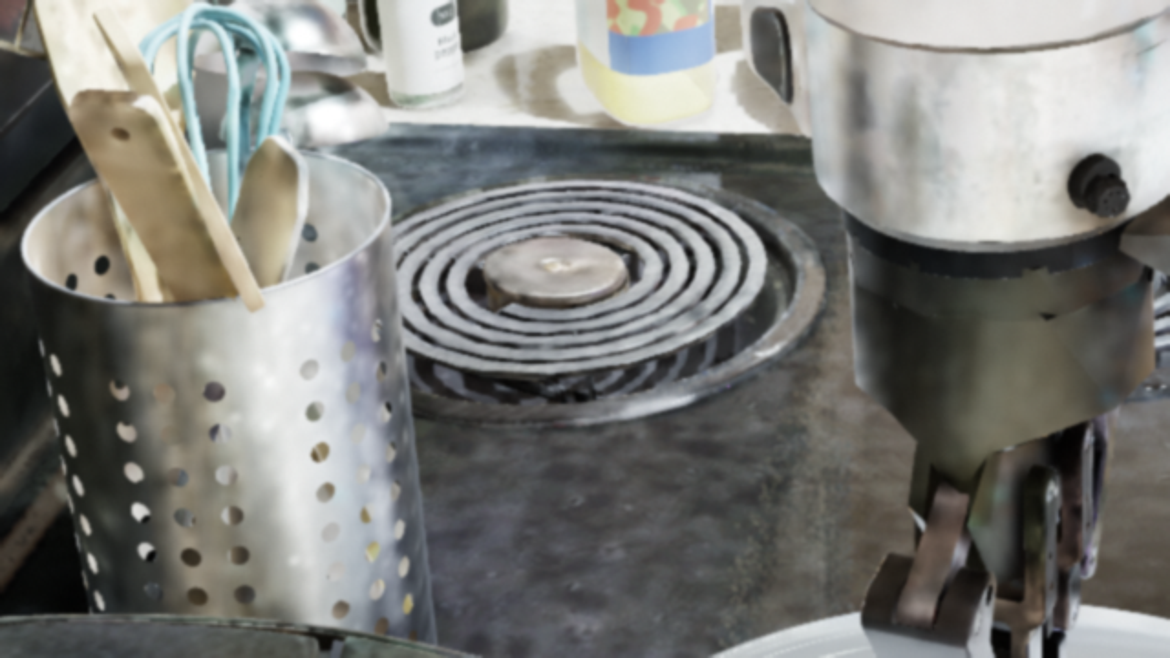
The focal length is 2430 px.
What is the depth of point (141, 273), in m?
0.821
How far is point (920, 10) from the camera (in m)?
0.518
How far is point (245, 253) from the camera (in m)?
0.770
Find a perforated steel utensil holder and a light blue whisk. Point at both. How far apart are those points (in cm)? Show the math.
Perforated steel utensil holder: at (269, 457), depth ≈ 76.2 cm
Light blue whisk: at (255, 33), depth ≈ 79.6 cm
Difference in the image plane ≈ 13.7 cm
Depth difference = 79.6 - 76.2 = 3.4 cm
Distance = sqrt(difference in the image plane^2 + depth difference^2) = sqrt(13.7^2 + 3.4^2) = 14.1 cm
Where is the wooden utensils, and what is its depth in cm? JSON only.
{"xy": [147, 187], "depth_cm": 69.1}
